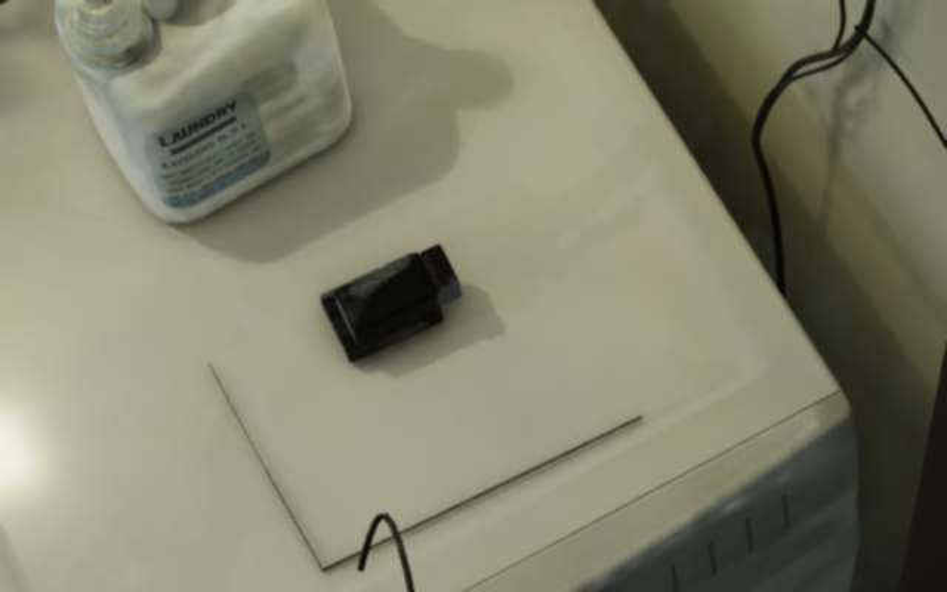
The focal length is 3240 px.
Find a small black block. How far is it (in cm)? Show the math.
Pixel: (409, 292)
Edges: (332, 330), (455, 274)
Size in pixels = √((455 − 332)² + (330 − 274)²) = 135 px
True size ≈ 10.9 cm
Distance from the camera = focal length × true size ÷ size in pixels = 3240 × 10.9 ÷ 135 = 261.6 cm
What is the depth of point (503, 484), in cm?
251.2
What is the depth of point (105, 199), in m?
2.64
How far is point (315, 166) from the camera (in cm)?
263.5
